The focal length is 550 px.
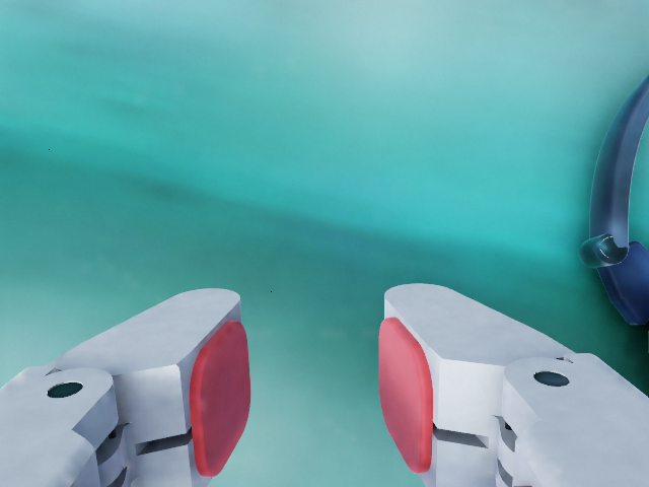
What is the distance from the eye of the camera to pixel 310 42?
254 millimetres

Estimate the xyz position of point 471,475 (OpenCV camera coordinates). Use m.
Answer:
(0.030, 0.047, 0.113)

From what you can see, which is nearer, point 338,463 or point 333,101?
point 338,463

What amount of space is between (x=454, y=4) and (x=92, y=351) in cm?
22.1

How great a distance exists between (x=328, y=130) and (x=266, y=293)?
7.8 cm

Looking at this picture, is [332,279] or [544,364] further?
[332,279]

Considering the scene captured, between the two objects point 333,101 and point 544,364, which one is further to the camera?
point 333,101

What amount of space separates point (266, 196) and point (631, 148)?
14.9 cm

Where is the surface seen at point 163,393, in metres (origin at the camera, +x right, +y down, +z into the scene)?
(-0.032, 0.030, 0.110)

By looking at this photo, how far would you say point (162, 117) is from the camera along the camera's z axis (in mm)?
250

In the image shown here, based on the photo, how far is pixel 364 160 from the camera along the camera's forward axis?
0.802 ft

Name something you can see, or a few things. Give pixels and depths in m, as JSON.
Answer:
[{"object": "dark blue headphones", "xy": [633, 268], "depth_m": 0.220}]

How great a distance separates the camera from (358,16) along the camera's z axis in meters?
0.255

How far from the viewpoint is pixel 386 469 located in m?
0.224

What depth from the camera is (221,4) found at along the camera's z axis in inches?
10.15

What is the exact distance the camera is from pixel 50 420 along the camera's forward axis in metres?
0.089

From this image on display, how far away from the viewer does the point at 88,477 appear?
0.080m

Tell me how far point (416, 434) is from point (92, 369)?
0.067m
